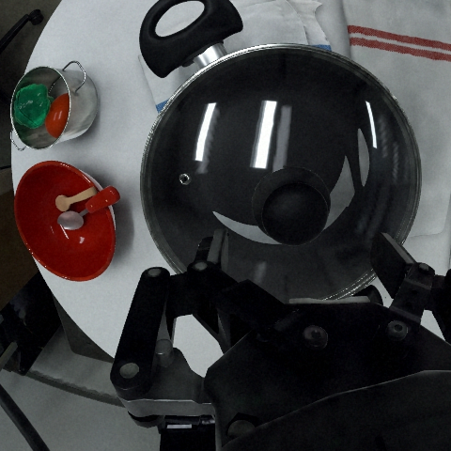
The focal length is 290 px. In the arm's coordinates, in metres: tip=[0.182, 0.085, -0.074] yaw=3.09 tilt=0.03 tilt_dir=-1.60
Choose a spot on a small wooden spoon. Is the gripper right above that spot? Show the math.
Small wooden spoon: pixel (62, 203)
Going straight down, the gripper lands at: (295, 225)
Offset right in the image: about -0.283 m
Offset up in the image: about -0.039 m (measured parallel to the ground, though from here the point appears above the landing spot)
Image right, in the arm's axes = (cos(yaw), sin(yaw)) = (cos(3.09), sin(3.09)) = (-0.999, 0.052)
Image up, in the arm's axes = (-sin(yaw), cos(yaw)) = (-0.052, -0.999)
Move = offset right * image right + offset up * image up = -0.283 * (-0.999, 0.052) + (-0.039) * (-0.052, -0.999) = (0.285, 0.024) m
Target = tip + move = (0.182, 0.085) + (0.285, 0.024) = (0.467, 0.109) m
Length of the move = sqrt(0.285^2 + 0.024^2) = 0.286 m
Lined up (within 0.02 m)? 0.286 >= 0.02, so no
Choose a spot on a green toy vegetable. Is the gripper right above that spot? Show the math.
Green toy vegetable: pixel (37, 101)
Going straight down, the gripper lands at: (295, 225)
Offset right in the image: about -0.259 m
Offset up in the image: about 0.098 m
Image right, in the arm's axes = (cos(yaw), sin(yaw)) = (cos(3.09), sin(3.09)) = (-0.999, 0.052)
Image up, in the arm's axes = (-sin(yaw), cos(yaw)) = (-0.052, -0.999)
Move = offset right * image right + offset up * image up = -0.259 * (-0.999, 0.052) + 0.098 * (-0.052, -0.999) = (0.254, -0.111) m
Target = tip + move = (0.182, 0.085) + (0.254, -0.111) = (0.436, -0.026) m
Length of the move = sqrt(0.254^2 + (-0.111)^2) = 0.277 m
Lined up (within 0.02 m)? 0.277 >= 0.02, so no
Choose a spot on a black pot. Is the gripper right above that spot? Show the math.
Black pot: pixel (219, 25)
Going straight down, the gripper lands at: (295, 225)
Offset right in the image: about -0.057 m
Offset up in the image: about 0.138 m
Image right, in the arm's axes = (cos(yaw), sin(yaw)) = (cos(3.09), sin(3.09)) = (-0.999, 0.052)
Image up, in the arm's axes = (-sin(yaw), cos(yaw)) = (-0.052, -0.999)
Move = offset right * image right + offset up * image up = -0.057 * (-0.999, 0.052) + 0.138 * (-0.052, -0.999) = (0.050, -0.141) m
Target = tip + move = (0.182, 0.085) + (0.050, -0.141) = (0.232, -0.056) m
Length of the move = sqrt(0.050^2 + (-0.141)^2) = 0.150 m
Lined up (within 0.02 m)? 0.150 >= 0.02, so no
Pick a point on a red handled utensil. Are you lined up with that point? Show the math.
Red handled utensil: pixel (110, 196)
Going straight down, the gripper lands at: (295, 225)
Offset right in the image: about -0.160 m
Offset up in the image: about -0.004 m
Image right, in the arm's axes = (cos(yaw), sin(yaw)) = (cos(3.09), sin(3.09)) = (-0.999, 0.052)
Image up, in the arm's axes = (-sin(yaw), cos(yaw)) = (-0.052, -0.999)
Move = offset right * image right + offset up * image up = -0.160 * (-0.999, 0.052) + (-0.004) * (-0.052, -0.999) = (0.160, -0.004) m
Target = tip + move = (0.182, 0.085) + (0.160, -0.004) = (0.342, 0.081) m
Length of the move = sqrt(0.160^2 + (-0.004)^2) = 0.160 m
Lined up (within 0.02 m)? 0.160 >= 0.02, so no
